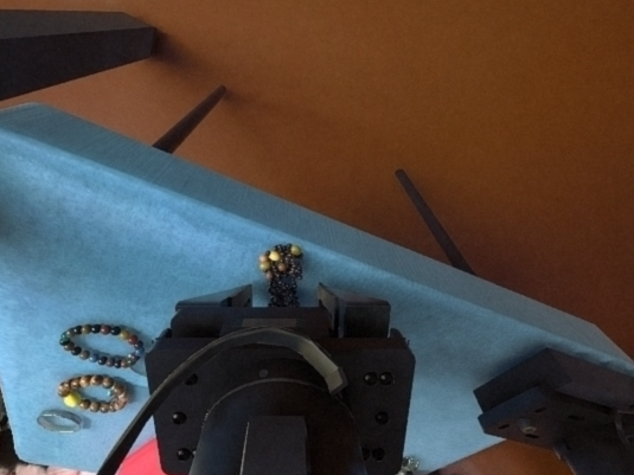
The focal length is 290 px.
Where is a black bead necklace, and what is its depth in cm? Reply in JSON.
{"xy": [285, 268], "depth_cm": 20.1}
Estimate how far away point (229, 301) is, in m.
0.147
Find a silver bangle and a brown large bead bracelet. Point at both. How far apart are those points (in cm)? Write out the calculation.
Silver bangle: pixel (65, 415), depth ≈ 34.7 cm
Brown large bead bracelet: pixel (94, 406), depth ≈ 32.5 cm
Gap in the image plane ≈ 5.4 cm
Depth gap = 34.7 − 32.5 = 2.2 cm
Distance = √(gap in the image plane² + depth gap²) = √(5.4² + 2.2²) = 5.8 cm
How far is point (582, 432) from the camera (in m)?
0.238
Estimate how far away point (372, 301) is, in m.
0.137
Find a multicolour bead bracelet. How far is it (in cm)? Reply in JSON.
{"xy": [102, 360], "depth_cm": 27.0}
